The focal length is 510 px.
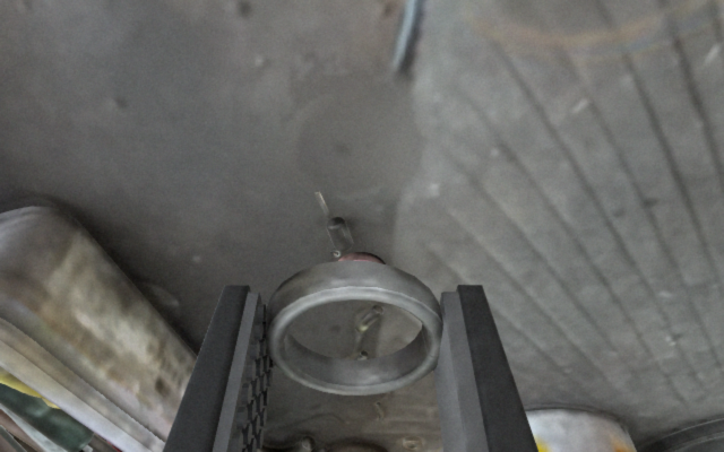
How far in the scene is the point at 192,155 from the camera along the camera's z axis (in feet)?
0.511

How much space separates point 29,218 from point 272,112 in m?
0.084

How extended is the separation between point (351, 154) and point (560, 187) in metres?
0.067

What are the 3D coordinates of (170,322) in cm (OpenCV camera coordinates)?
(-7.7, 3.9, 20.7)

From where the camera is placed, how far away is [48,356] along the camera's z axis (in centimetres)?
13.4

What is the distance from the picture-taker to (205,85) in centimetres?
14.1

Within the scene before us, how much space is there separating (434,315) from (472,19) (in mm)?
80

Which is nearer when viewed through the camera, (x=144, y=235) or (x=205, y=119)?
(x=205, y=119)

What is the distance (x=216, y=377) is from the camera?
78 millimetres

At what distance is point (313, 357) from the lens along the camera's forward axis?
0.104m

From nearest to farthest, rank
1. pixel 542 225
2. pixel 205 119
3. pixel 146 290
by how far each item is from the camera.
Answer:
pixel 205 119
pixel 542 225
pixel 146 290

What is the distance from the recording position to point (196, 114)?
0.147 m

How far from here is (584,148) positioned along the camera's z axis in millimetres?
154

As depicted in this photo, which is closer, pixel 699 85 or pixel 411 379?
pixel 411 379

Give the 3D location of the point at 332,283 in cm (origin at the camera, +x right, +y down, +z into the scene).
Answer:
(-0.5, 0.9, 8.5)

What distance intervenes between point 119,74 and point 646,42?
14.0 cm

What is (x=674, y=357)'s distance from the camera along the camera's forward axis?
221 millimetres
